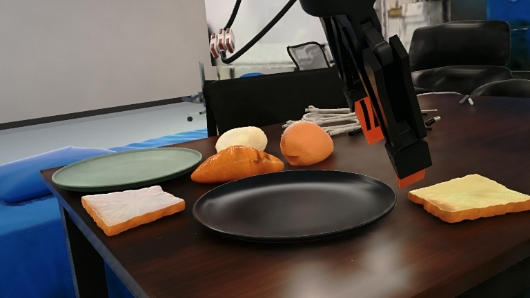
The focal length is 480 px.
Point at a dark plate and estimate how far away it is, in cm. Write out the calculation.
Position in the image: (285, 201)
Edge pixels: (192, 213), (397, 199)
Span in the image = sqrt((397 - 192)^2 + (213 - 199)^2) = 205 px
Actual span: about 25.0 cm
Distance from the camera = focal length * actual span / span in the image = 480 * 25.0 / 205 = 58.5 cm
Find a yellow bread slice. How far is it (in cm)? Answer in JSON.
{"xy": [439, 202], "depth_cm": 56.1}
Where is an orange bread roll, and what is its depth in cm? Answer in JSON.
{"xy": [299, 142], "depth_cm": 81.5}
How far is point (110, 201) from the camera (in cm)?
66.0
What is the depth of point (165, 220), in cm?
62.2
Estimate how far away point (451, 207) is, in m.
0.537
